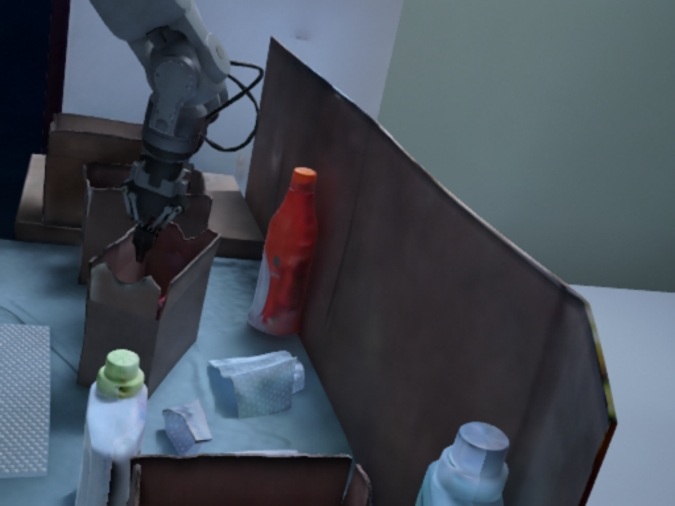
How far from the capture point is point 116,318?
43.25 inches

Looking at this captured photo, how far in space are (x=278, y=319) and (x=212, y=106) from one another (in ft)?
1.26

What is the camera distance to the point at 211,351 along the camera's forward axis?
1.31 m

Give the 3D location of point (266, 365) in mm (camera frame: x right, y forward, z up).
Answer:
(-108, 1220, -172)

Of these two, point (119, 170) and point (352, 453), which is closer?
point (352, 453)

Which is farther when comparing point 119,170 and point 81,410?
point 119,170

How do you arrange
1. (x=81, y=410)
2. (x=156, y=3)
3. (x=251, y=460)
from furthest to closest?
(x=81, y=410), (x=156, y=3), (x=251, y=460)

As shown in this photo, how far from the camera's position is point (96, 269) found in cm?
107.5

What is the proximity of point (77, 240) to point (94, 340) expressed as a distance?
1.741ft

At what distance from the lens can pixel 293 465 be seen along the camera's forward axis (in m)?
0.77

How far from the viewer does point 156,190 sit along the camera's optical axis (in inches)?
42.15

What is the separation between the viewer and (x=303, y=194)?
132.3cm

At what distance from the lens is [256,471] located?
0.76 m

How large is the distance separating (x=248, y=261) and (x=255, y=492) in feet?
3.11

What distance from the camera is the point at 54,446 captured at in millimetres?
1012

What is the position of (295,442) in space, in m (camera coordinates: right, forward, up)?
(-0.058, 1.124, -0.266)

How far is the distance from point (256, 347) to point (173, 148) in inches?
17.48
